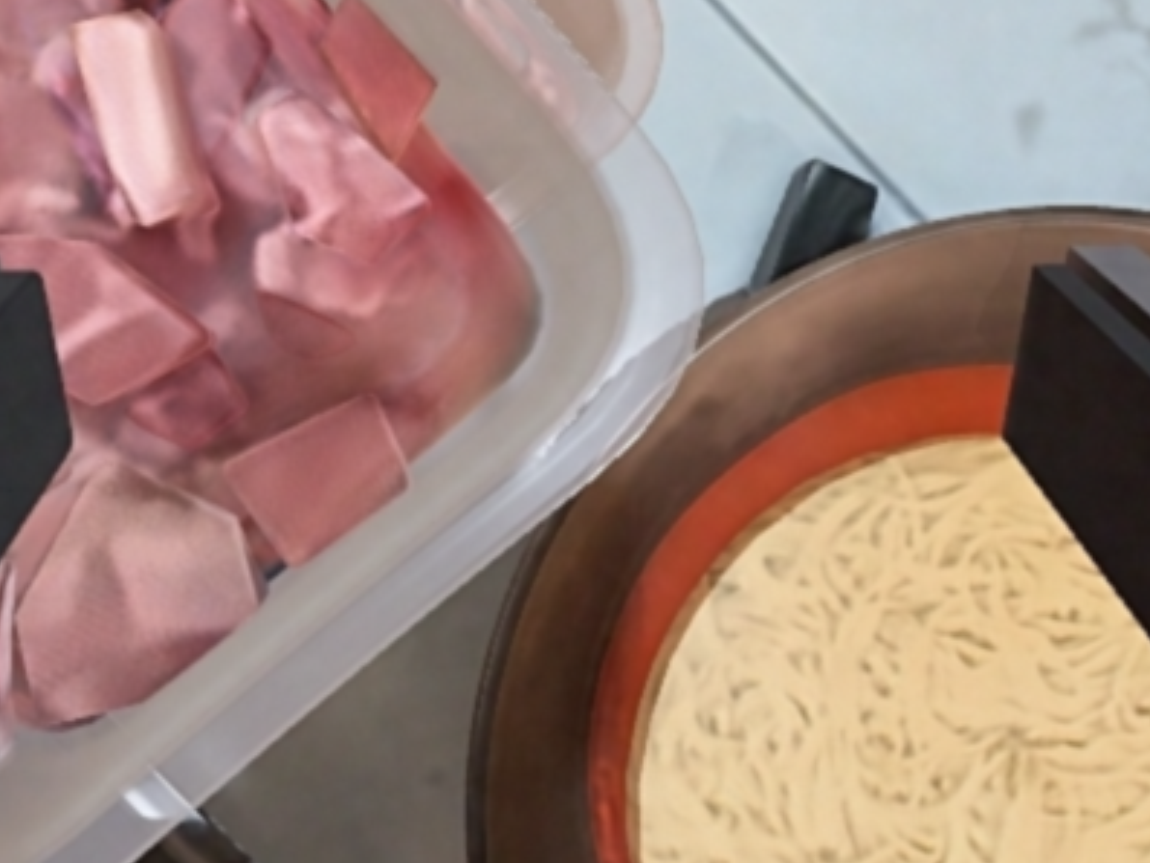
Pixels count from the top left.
Query: How much jaw opening does the pork chunk at (x=331, y=201) require? Roughly is fine. Say it as you would aloud.
Result: three centimetres
Query: How far is the pork chunk at (x=331, y=201) from me, looking through this camera? Roughly is fine. Say it as you would aloud.
Result: thirty-four centimetres
Query: how long the pork chunk at (x=331, y=201) is? Roughly is fine. Say it as you would aloud.
Result: five centimetres
